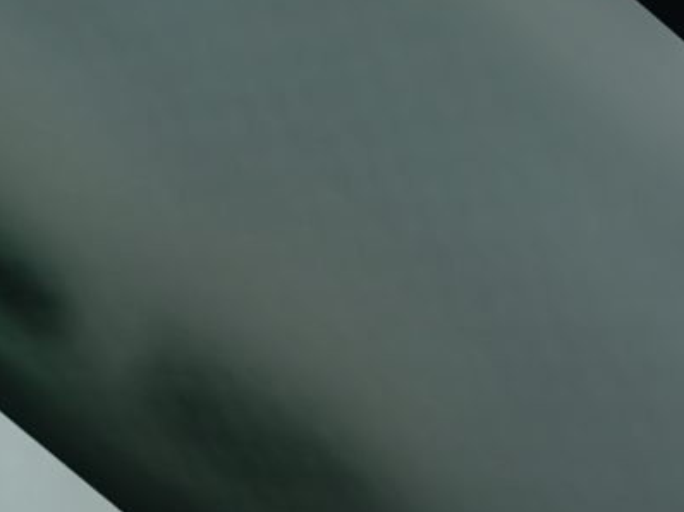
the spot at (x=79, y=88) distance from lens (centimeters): 75.6
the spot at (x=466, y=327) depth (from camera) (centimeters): 72.9
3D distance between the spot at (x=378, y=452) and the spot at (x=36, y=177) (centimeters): 9.2
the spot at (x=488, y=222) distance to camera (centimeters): 70.5
